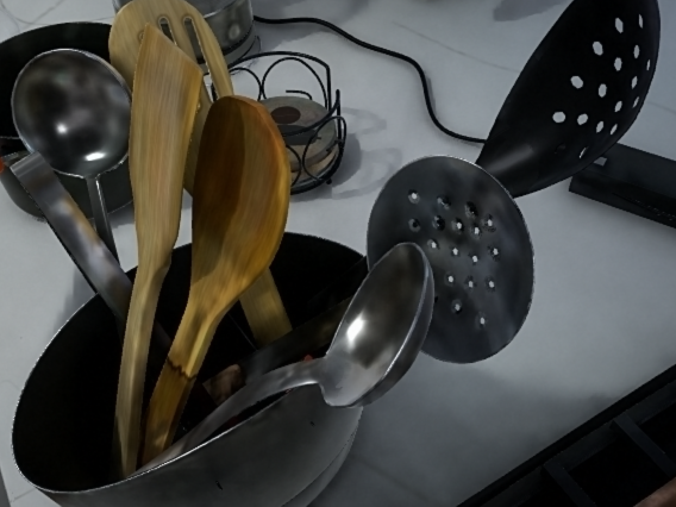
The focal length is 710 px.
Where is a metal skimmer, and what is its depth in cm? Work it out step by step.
Pixel: (508, 312)
Edges: (398, 169), (510, 341)
Span in pixels = √((510 − 398)² + (341 − 169)²) = 205 px
Physical span ≈ 8.4 cm
Distance = focal length × physical span / span in pixels = 710 × 8.4 / 205 = 29.1 cm
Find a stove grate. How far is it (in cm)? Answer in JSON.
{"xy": [625, 431], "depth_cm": 43.9}
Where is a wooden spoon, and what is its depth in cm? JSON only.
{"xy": [224, 245], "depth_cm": 31.0}
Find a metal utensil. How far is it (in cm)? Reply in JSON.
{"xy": [346, 380], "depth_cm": 29.4}
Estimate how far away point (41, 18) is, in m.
0.900
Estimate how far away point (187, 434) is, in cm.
36.1
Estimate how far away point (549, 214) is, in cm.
60.9
